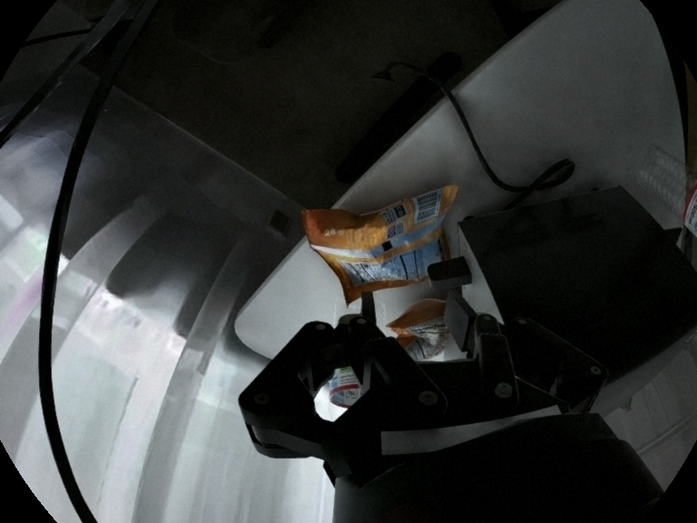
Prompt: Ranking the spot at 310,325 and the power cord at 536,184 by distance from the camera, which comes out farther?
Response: the power cord at 536,184

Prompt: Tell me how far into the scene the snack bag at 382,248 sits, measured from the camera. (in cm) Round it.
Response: 24 centimeters

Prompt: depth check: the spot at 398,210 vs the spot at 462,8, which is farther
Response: the spot at 462,8

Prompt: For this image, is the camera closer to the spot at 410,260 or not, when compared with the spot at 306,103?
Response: yes

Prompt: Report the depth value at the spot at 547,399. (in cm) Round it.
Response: 6 centimeters

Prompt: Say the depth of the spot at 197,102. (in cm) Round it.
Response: 79 centimeters

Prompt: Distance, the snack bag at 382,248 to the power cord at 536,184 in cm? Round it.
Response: 17 centimeters

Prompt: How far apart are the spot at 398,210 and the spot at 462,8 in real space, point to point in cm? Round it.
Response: 93 centimeters

